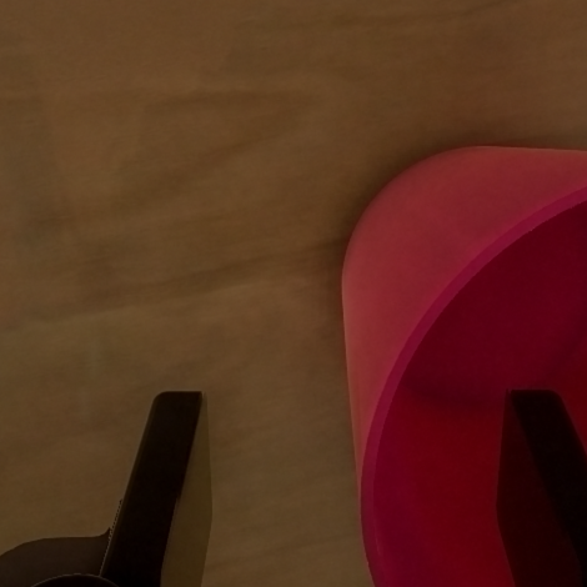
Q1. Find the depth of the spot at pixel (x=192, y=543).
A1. Approx. 11.1cm

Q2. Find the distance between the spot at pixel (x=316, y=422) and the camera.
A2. Approx. 19.8cm

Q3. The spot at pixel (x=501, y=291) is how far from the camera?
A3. Approx. 19.0cm

